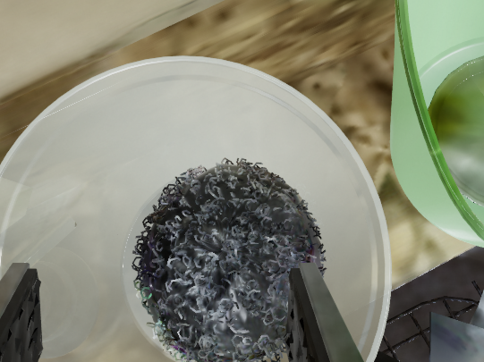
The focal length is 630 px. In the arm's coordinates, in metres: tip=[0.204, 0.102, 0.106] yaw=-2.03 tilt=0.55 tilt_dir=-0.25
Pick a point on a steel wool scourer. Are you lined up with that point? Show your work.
Steel wool scourer: at (219, 301)
Where the gripper would land: (206, 305)
Error right in the image ~ 0.005 m
Error up in the image ~ 0.001 m
Image right, in the arm's axes = (cos(yaw), sin(yaw)) = (cos(-2.03), sin(-2.03)) = (-0.443, -0.896)
Image up, in the arm's axes = (-sin(yaw), cos(yaw)) = (0.896, -0.443)
Move = error right * image right + error up * image up = 0.005 * (-0.443, -0.896) + 0.001 * (0.896, -0.443) = (-0.001, -0.005) m
Target = tip + move = (0.204, 0.102) + (-0.001, -0.005) = (0.203, 0.097) m
Length of the move = sqrt((-0.001)**2 + (-0.005)**2) = 0.005 m
Lined up (within 0.02 m)? 0.005 < 0.02, so yes
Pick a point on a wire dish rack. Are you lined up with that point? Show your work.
Wire dish rack: at (471, 307)
Where the gripper would land: (206, 305)
Error right in the image ~ 0.161 m
Error up in the image ~ -0.004 m
Image right, in the arm's axes = (cos(yaw), sin(yaw)) = (cos(-2.03), sin(-2.03)) = (-0.443, -0.896)
Image up, in the arm's axes = (-sin(yaw), cos(yaw)) = (0.896, -0.443)
Move = error right * image right + error up * image up = 0.161 * (-0.443, -0.896) + (-0.004) * (0.896, -0.443) = (-0.075, -0.142) m
Target = tip + move = (0.204, 0.102) + (-0.075, -0.142) = (0.129, -0.040) m
Length of the move = sqrt((-0.075)**2 + (-0.142)**2) = 0.161 m
Lined up (within 0.02 m)? 0.161 >= 0.02, so no
